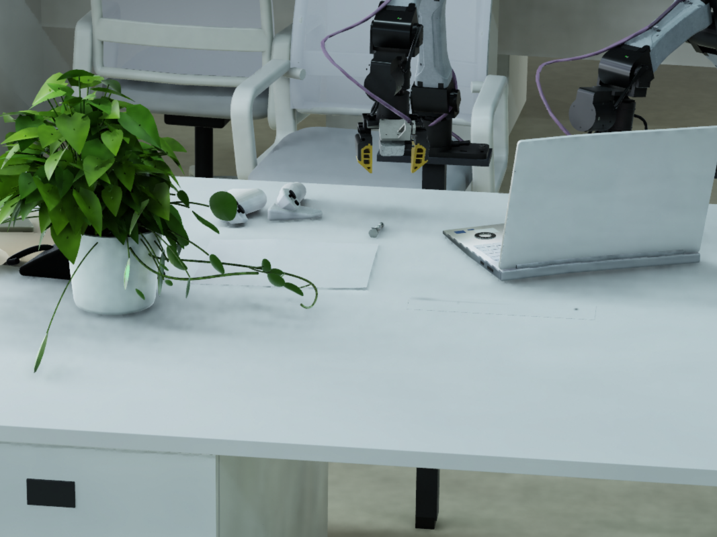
<question>Can you tell how far the green plant at pixel 98,235 is from the camera, in centimetres? No need to be exact.</question>
<answer>roughly 409 cm</answer>
<question>The surface at 212,239 to the open laptop at pixel 559,211, how far, in centimetres? No need to be exact.</question>
<answer>roughly 61 cm</answer>
<question>The white controller at pixel 288,207 and the green plant at pixel 98,235: distance, in centimetres? No need to be exact.</question>
<answer>roughly 54 cm</answer>
<question>Give me the range from the camera to the open laptop at pixel 559,211. (in centimetres) No need to be exact.</question>
<answer>roughly 423 cm</answer>
<question>Measure the black wedge at pixel 48,260 to the surface at 402,72, straight line. (in centimetres) No need to be exact.</question>
<answer>roughly 70 cm</answer>
<question>What's the depth of the black wedge at pixel 48,260 in this frame, in centimetres? No need to be exact.</question>
<answer>roughly 423 cm</answer>
<question>Depth check: which is nearer the camera, the surface at 106,205 or the surface at 319,529?</question>
<answer>the surface at 106,205</answer>
